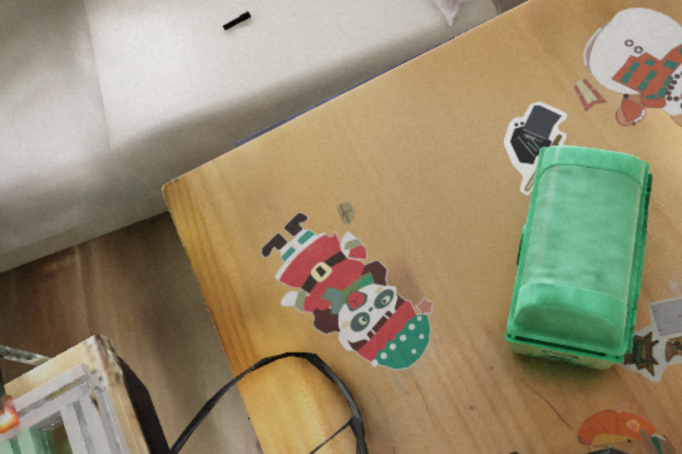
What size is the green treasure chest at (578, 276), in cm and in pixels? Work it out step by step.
Actual size: about 14.3 cm
Endpoints: (565, 362), (598, 149)
Size in the image = sqrt((598 - 565)^2 + (362 - 149)^2) = 216 px
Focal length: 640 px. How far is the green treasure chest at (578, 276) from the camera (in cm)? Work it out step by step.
Depth = focal length * actual size / size in the image = 640 * 14.3 / 216 = 42.4 cm
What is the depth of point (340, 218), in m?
0.53
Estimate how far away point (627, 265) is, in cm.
39.9
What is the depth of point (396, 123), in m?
0.56
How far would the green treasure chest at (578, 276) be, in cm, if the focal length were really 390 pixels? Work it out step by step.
Depth = focal length * actual size / size in the image = 390 * 14.3 / 216 = 25.8 cm
